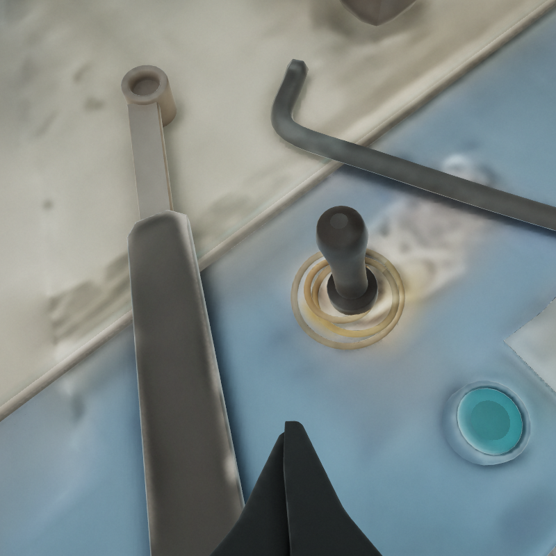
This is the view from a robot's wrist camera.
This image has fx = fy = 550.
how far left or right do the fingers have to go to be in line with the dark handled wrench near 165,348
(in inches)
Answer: 1.8 in left, approximately.
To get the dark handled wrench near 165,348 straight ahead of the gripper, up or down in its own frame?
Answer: Move the gripper down.
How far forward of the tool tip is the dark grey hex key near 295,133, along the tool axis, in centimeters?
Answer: 16.1 cm or so.
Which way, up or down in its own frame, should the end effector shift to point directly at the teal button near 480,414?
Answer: It's down.
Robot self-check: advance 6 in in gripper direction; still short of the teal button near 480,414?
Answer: No
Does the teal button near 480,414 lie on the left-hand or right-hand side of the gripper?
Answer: right
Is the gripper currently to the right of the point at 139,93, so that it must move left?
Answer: Yes
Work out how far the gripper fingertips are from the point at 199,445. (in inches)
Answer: Roughly 3.5 in.
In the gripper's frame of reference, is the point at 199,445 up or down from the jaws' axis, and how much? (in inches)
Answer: Move the gripper 2.3 in down.
